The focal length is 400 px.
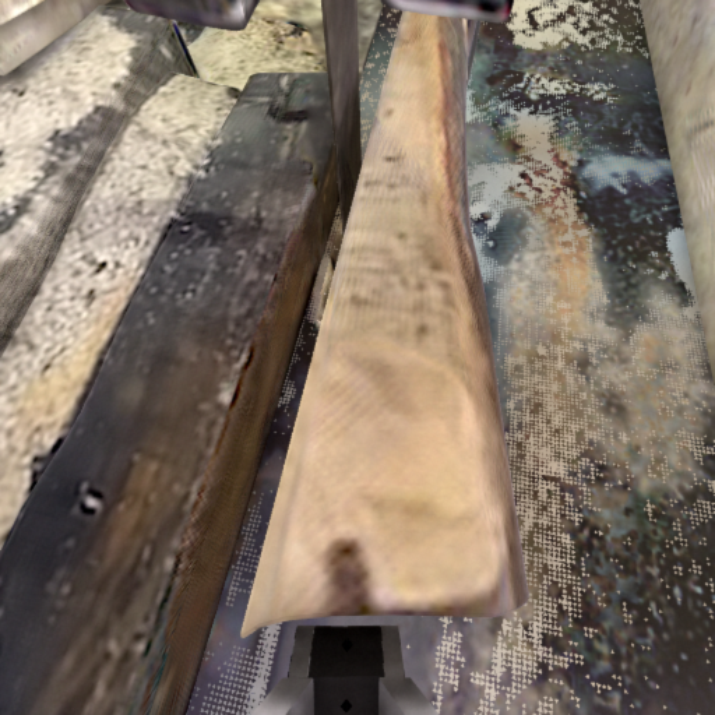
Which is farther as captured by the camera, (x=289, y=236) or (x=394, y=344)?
(x=289, y=236)

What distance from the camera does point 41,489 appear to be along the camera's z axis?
0.17 metres

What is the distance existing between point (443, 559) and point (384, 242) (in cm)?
10.0

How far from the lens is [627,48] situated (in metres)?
0.37

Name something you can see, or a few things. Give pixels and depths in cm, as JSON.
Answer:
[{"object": "pale wooden plank", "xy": [348, 518], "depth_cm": 10.3}]

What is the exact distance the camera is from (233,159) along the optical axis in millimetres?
247

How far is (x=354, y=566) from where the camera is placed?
0.10m

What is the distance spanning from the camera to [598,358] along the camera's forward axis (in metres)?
0.24

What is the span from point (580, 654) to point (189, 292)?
0.25 m

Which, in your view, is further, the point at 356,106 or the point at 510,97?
the point at 510,97

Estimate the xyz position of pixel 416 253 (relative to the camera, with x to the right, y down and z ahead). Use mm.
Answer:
(20, -36, 138)

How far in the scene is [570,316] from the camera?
249 mm

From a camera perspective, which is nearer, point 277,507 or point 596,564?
point 277,507

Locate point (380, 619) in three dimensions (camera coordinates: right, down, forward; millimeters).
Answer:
(11, 120, 185)

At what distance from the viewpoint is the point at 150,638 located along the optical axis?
144 mm

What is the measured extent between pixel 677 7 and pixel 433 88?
31.6 centimetres

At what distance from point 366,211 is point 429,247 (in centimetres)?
2.8

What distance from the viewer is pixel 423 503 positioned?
103mm
